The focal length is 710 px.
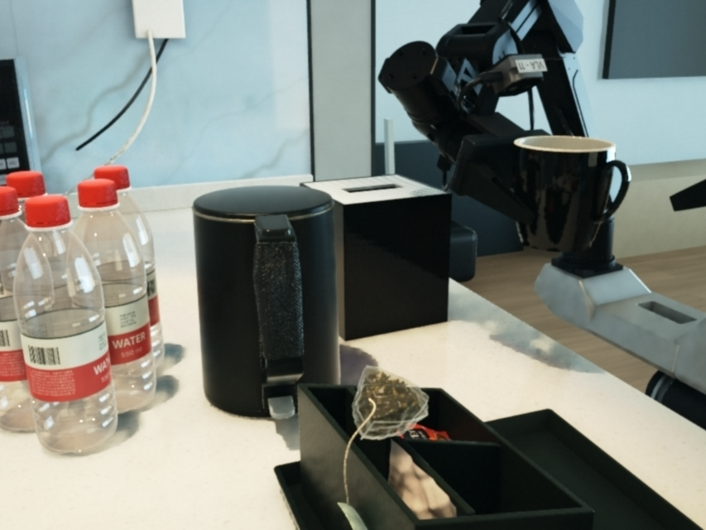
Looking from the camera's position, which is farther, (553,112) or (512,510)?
(553,112)

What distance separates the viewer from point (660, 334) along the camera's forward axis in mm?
984

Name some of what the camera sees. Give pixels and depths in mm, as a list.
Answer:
- tea bag (398, 408): 386 mm
- tissue box (410, 190): 787 mm
- black kettle (291, 242): 527 mm
- water bottle (59, 261): 520 mm

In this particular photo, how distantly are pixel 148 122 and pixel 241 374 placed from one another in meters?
0.860

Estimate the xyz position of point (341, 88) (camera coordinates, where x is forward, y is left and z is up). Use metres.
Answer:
(1.447, 0.024, 0.361)

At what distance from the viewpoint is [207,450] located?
1.863ft

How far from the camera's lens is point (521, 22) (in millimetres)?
791

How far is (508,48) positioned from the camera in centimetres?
76.1

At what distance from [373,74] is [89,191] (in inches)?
38.73

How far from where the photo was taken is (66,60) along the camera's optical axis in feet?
4.100

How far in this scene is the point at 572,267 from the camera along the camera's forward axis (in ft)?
3.718

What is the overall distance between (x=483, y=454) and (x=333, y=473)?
0.324ft

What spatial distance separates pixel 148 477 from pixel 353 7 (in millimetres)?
1115

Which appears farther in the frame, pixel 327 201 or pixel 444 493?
pixel 327 201

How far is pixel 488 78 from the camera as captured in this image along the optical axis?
64.1 cm

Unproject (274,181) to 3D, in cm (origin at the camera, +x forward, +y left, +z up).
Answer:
(143.7, 15.9, 16.8)

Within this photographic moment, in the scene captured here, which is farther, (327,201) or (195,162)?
(195,162)

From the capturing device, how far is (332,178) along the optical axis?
4.905 ft
